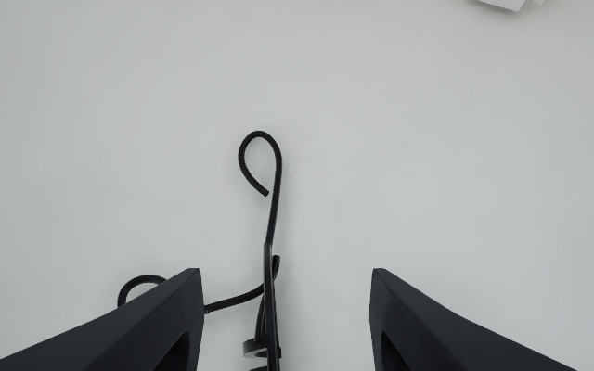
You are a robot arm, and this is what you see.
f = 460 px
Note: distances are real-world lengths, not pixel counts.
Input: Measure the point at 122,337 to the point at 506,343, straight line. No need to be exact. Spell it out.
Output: five centimetres
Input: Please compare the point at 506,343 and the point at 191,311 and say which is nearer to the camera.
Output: the point at 506,343
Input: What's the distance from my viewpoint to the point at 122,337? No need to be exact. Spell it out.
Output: six centimetres
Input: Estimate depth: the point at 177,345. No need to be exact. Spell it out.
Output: nine centimetres
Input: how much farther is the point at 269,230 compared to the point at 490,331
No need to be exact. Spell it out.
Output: ten centimetres
